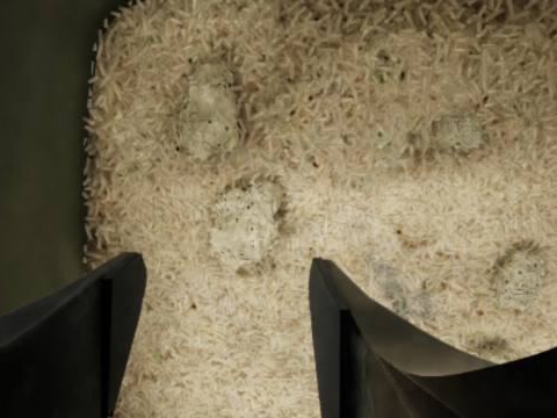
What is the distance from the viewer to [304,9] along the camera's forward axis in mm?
181

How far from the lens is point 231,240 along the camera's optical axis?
195mm

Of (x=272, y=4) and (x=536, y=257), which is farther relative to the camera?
(x=536, y=257)

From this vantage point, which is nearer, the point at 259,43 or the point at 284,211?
the point at 259,43

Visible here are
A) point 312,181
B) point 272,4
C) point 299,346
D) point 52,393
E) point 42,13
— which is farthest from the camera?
point 299,346

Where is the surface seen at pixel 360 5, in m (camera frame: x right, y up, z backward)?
(0.032, 0.079, -0.181)

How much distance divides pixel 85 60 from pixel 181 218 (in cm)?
7.7

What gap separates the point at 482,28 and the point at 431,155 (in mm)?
52

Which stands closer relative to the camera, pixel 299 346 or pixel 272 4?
pixel 272 4

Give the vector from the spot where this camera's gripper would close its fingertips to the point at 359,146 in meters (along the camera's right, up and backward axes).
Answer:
(0.049, 0.039, -0.060)

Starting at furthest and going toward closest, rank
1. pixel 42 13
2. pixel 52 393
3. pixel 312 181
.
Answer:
pixel 312 181, pixel 42 13, pixel 52 393

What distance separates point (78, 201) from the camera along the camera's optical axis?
0.203 m

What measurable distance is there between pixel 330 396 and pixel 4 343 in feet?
0.229

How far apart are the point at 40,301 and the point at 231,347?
0.144 meters

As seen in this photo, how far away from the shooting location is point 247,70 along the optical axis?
0.627ft

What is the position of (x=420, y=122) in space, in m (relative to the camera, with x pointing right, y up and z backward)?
(0.059, 0.036, -0.196)

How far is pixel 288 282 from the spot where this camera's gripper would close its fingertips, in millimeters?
84

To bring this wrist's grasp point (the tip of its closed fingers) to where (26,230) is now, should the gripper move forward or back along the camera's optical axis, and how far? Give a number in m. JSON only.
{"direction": "forward", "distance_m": 0.033}

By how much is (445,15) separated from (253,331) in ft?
0.529

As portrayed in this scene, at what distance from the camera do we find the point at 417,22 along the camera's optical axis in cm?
18.3

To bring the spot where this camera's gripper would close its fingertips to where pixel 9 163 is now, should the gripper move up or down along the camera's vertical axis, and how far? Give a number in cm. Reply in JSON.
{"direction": "up", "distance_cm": 2.9}

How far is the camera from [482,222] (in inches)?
8.28

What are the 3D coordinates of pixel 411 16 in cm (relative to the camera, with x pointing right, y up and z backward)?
(5.1, 7.4, -18.2)

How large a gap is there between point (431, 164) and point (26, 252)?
0.552ft

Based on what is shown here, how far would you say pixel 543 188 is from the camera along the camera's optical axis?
20.7cm

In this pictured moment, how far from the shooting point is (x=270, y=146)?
0.198m

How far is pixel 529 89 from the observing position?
0.192 meters
